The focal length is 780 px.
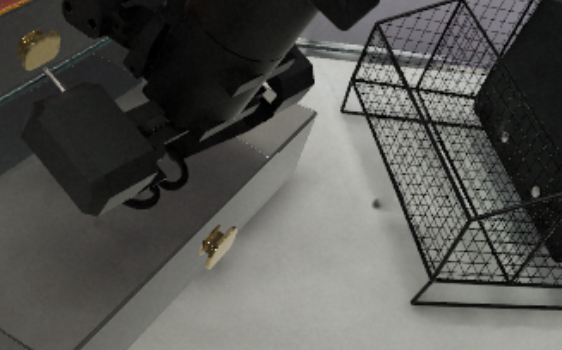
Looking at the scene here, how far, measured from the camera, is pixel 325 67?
2.813 ft

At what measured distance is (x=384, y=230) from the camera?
69.3cm

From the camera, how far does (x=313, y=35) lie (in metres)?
0.960

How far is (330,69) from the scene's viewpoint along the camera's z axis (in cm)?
85.8

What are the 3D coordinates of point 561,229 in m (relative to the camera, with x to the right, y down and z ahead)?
(0.236, 0.045, 0.657)

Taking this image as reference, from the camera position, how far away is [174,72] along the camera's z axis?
401mm

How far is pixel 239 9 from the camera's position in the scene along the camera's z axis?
0.359 metres

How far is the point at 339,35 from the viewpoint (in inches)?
38.15

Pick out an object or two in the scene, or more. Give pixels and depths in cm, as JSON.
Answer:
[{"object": "black wire file basket", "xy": [547, 307], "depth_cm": 67.5}]

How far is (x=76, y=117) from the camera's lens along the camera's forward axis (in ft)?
1.250
